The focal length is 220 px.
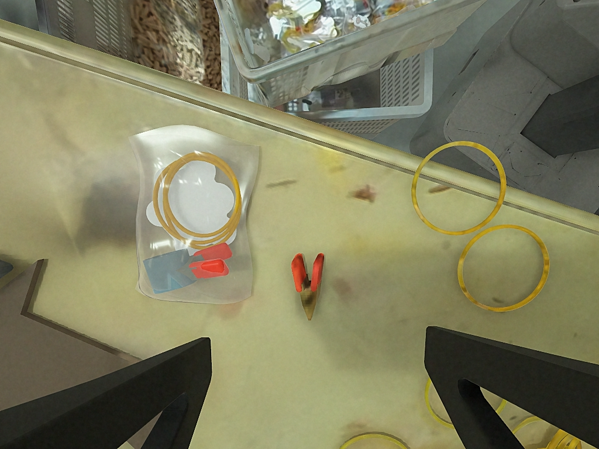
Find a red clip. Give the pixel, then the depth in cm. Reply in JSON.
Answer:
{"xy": [309, 301], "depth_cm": 11.3}

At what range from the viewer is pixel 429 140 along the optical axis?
65.6 cm

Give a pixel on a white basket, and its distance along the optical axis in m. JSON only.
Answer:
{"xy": [435, 20], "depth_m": 0.381}

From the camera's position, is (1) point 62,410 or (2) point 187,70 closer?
(1) point 62,410

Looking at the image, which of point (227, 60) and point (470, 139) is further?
point (470, 139)

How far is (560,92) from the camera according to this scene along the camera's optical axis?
1.780 feet

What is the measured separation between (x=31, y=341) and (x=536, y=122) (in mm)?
934

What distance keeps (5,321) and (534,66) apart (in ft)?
3.306

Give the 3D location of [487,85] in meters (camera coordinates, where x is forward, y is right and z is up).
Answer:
(0.573, 0.497, 0.367)

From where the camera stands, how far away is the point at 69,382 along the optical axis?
0.121 m

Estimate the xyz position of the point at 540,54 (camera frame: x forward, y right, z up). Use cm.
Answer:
(53.7, 59.7, 42.2)

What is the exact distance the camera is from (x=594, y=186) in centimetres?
59.8

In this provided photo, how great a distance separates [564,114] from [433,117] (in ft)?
0.915

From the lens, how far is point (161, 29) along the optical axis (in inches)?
28.09

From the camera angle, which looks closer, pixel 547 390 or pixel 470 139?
pixel 547 390

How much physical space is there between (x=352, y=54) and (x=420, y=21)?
10.9 cm

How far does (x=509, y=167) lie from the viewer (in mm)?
596

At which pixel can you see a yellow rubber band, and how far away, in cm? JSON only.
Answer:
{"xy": [461, 260], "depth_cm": 11.3}

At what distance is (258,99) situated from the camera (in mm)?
521

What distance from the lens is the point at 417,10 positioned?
12.72 inches

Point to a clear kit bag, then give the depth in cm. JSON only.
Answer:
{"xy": [210, 252], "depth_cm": 10.0}
